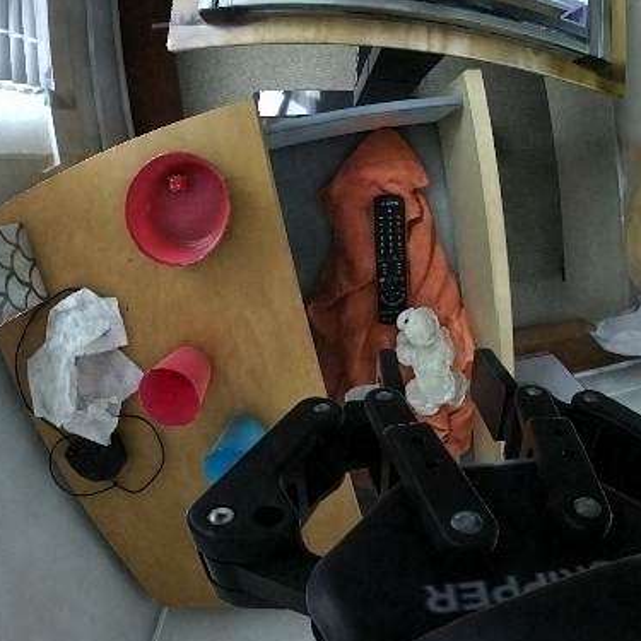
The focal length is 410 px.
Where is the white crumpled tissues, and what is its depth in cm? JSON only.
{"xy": [93, 378], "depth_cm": 46.4}
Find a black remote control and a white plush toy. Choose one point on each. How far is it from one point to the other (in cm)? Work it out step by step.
Black remote control: pixel (388, 226), depth ≈ 63.0 cm
White plush toy: pixel (424, 397), depth ≈ 66.8 cm
Difference across the image ≈ 27.8 cm
Depth difference = 66.8 - 63.0 = 3.8 cm
Straight-line distance = √(difference across the image² + depth difference²) = √(27.8² + 3.8²) = 28.1 cm
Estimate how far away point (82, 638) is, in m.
0.479
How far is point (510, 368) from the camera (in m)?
0.583
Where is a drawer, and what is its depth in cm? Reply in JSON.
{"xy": [458, 180], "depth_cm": 58.3}
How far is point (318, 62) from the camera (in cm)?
95.5
